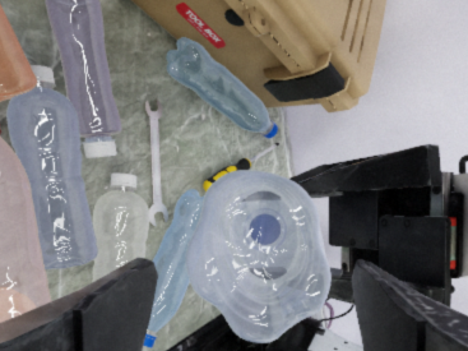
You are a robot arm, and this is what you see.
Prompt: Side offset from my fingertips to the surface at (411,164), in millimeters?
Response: 84 millimeters right

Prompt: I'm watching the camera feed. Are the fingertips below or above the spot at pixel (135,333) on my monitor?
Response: above

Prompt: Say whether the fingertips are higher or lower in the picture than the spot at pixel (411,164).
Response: lower

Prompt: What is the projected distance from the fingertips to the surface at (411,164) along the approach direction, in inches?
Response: 3.5 inches

